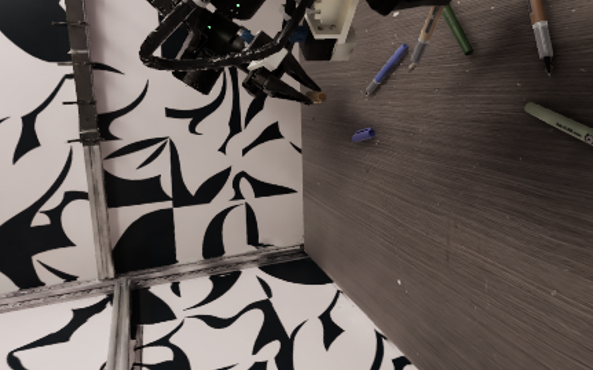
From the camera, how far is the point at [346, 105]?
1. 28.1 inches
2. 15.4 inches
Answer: 1.
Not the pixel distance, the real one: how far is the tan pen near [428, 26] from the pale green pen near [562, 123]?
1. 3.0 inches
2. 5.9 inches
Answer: 2.
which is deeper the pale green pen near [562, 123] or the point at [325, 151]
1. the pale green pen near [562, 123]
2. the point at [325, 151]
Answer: 2.
